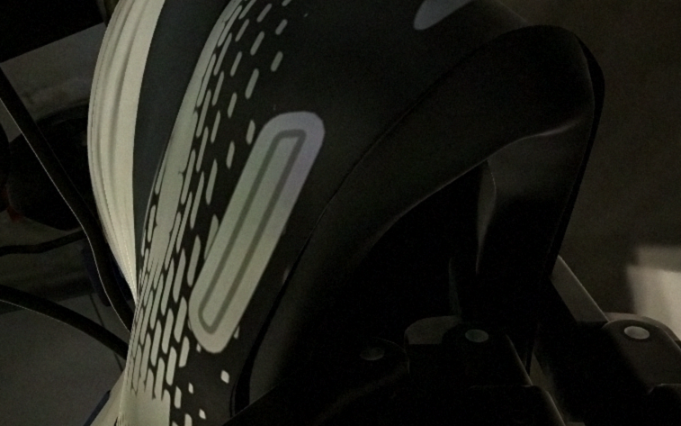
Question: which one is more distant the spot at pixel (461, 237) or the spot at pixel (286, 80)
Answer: The spot at pixel (461, 237)

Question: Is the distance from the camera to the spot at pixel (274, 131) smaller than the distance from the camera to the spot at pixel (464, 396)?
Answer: No

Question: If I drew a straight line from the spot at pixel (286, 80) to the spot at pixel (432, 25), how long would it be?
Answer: 0.027 m

